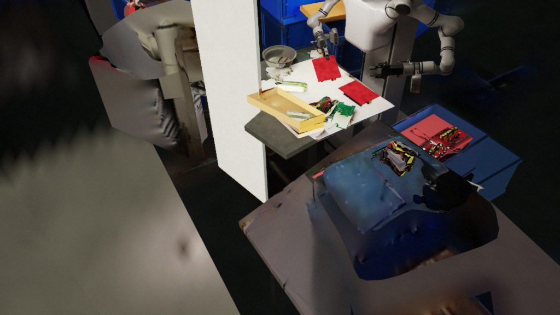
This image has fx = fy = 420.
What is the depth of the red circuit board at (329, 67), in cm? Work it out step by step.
Physical size ≈ 12.5 cm
Opposite edges: (315, 72), (337, 65)
Size in the image = sqrt((337 - 315)^2 + (72 - 65)^2) = 23 px
Distance = focal length * physical size / size in the image = 420 * 12.5 / 23 = 228.3 cm
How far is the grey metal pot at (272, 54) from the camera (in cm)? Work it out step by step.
Physical size ≈ 19.2 cm
Opposite edges: (262, 56), (295, 56)
Size in the image = 295 - 262 = 33 px
Distance = focal length * physical size / size in the image = 420 * 19.2 / 33 = 244.4 cm
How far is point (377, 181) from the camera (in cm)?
180.6
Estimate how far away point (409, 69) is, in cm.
189.0
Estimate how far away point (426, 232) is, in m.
1.645
